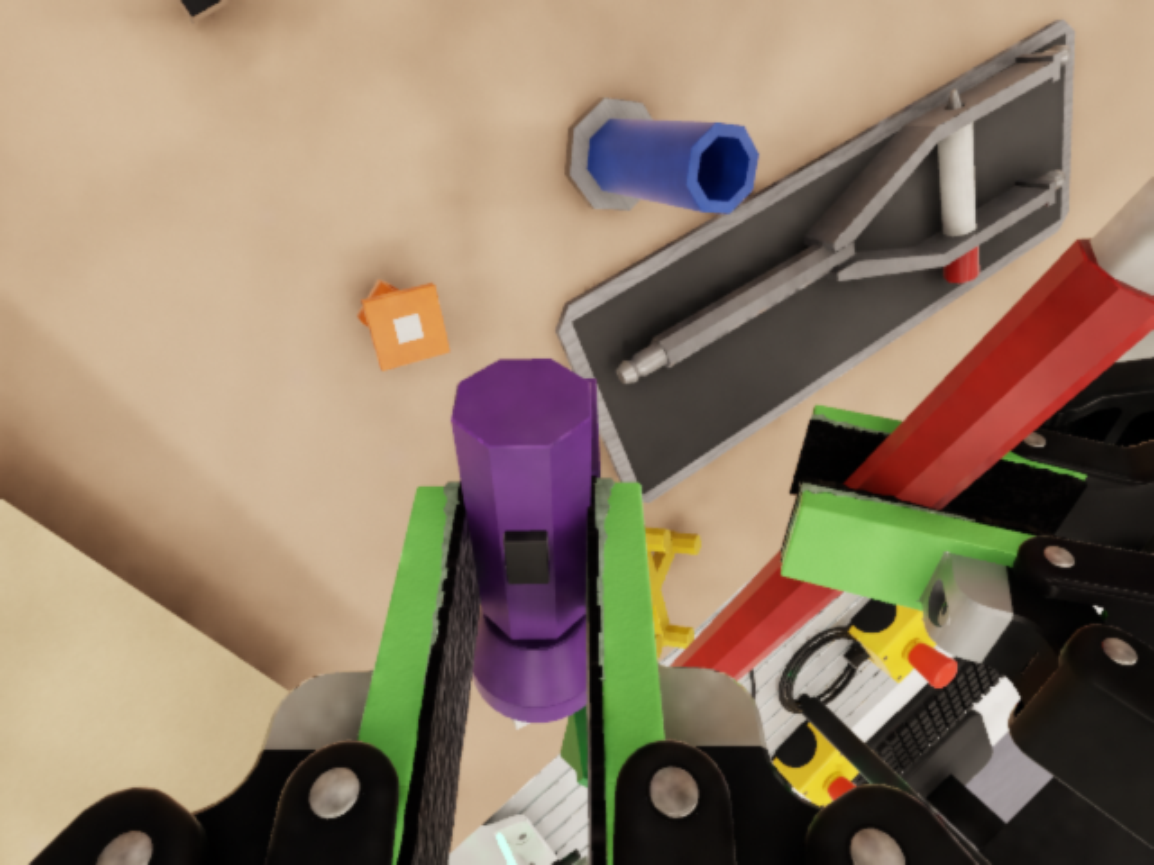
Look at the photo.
Query: Could you tell me the width of the orange square block in centimetres? Answer in JSON.
Result: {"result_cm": 2.8}
